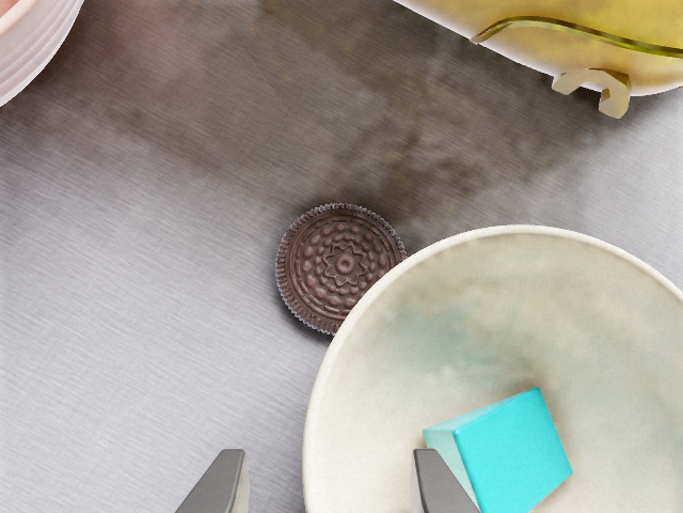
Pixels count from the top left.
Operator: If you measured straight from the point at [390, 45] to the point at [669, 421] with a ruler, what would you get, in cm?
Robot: 15.8 centimetres
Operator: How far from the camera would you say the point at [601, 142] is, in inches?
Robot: 10.5 inches
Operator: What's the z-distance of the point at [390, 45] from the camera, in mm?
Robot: 263 millimetres
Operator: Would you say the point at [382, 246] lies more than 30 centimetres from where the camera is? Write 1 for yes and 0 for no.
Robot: 0
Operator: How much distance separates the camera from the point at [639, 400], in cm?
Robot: 21.3 centimetres
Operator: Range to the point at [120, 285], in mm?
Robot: 227 millimetres
